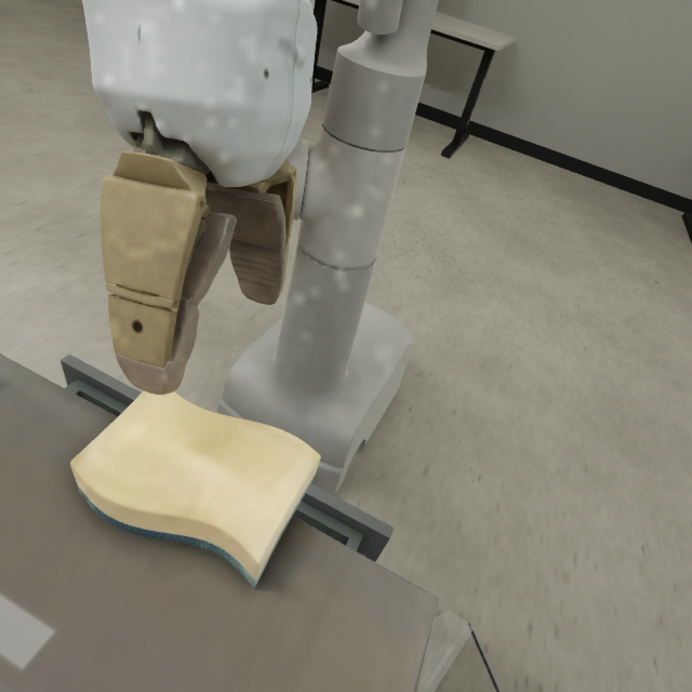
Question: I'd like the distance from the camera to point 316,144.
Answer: 75.0 centimetres

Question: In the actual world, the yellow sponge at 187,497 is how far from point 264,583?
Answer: 5.9 centimetres

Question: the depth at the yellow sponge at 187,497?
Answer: 22.7 centimetres

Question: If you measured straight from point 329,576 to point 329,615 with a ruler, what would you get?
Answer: 1.9 centimetres

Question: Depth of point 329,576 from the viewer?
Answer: 24.4 centimetres

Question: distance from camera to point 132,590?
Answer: 22.0 centimetres

